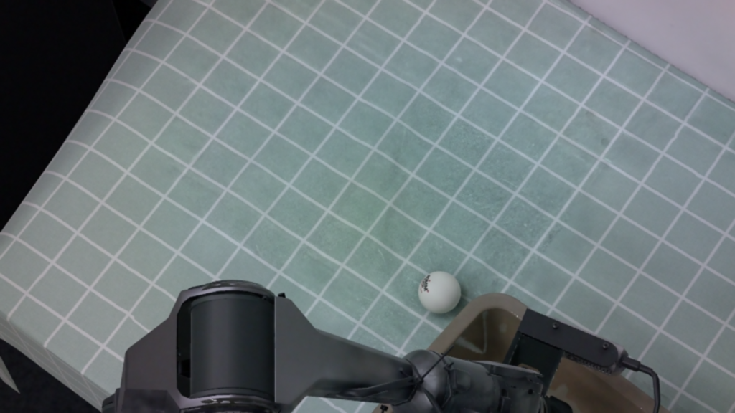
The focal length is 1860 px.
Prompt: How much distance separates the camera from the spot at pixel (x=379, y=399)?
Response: Looks like 4.5 ft.

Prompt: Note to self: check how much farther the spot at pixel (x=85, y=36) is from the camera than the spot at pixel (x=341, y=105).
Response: Just about 1.9 ft.

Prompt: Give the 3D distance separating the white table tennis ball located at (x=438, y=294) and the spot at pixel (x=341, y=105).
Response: It comes to 0.8 ft.

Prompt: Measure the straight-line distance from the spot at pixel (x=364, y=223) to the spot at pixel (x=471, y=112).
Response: I get 0.5 ft.

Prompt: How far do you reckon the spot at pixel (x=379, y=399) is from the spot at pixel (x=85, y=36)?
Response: 3.9 ft

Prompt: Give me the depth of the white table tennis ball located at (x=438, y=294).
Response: The depth is 5.8 ft.

